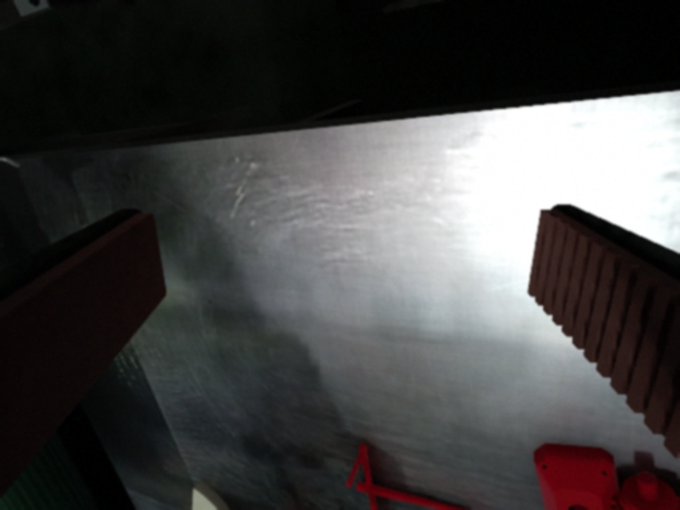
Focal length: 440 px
sideways alignment to the red branching sticks ... 0.7 inches to the right
L/R offset from the gripper to the point at (614, 468) ... 5.7 inches to the right
the point at (628, 485) from gripper fingertips ... 9.1 inches
the point at (672, 496) left/right from fingers ... 6.5 inches to the right
the red branching sticks vertical displacement from end effector boresight, wrist camera ... 9.8 inches down
